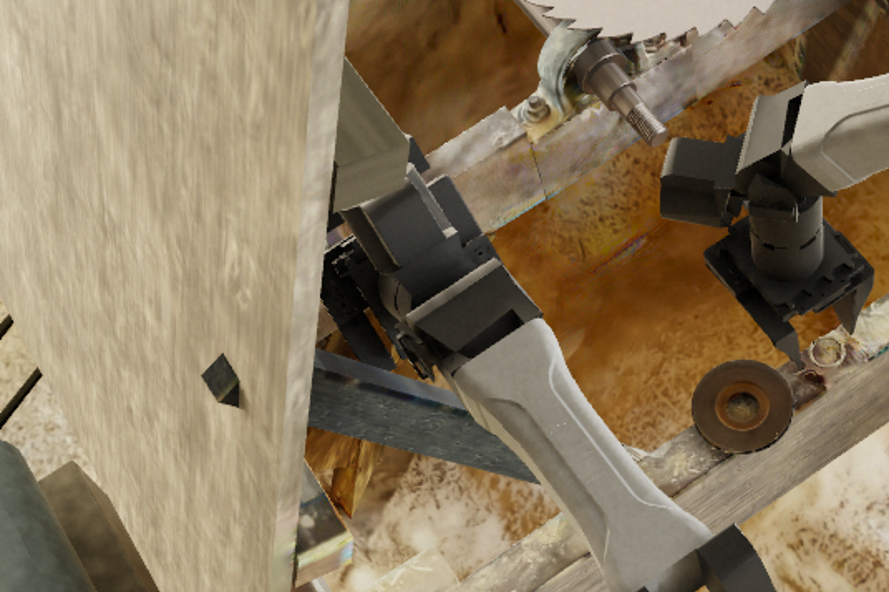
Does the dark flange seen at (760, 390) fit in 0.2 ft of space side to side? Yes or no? no
